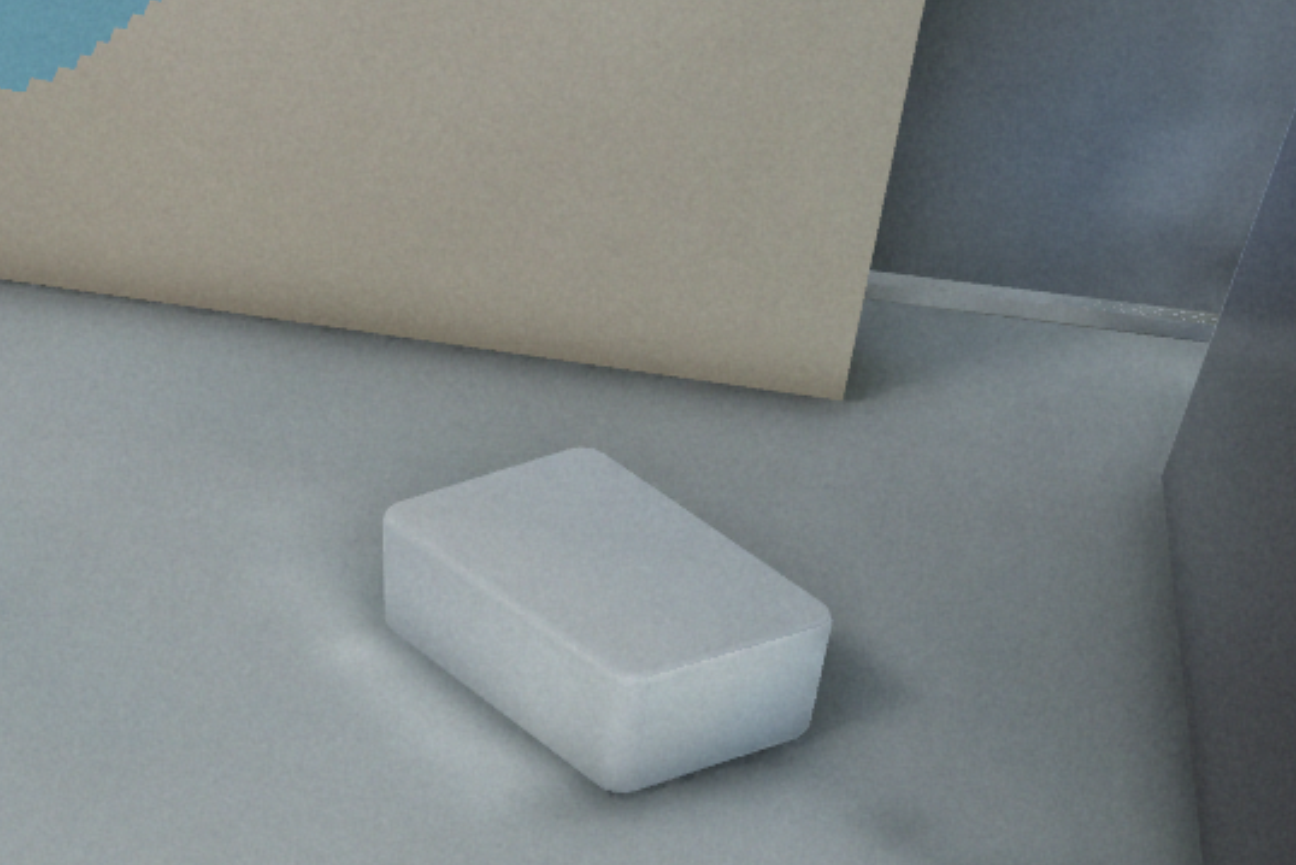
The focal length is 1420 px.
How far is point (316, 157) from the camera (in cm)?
19.4
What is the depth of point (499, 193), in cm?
19.0
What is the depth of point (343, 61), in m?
0.185
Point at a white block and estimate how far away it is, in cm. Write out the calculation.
Location: (509, 555)
Edges: (421, 496), (780, 742)
Span in pixels = √((780 - 421)² + (742 - 496)²) = 435 px
Physical span ≈ 4.3 cm
Depth = focal length × physical span / span in pixels = 1420 × 4.3 / 435 = 14.0 cm
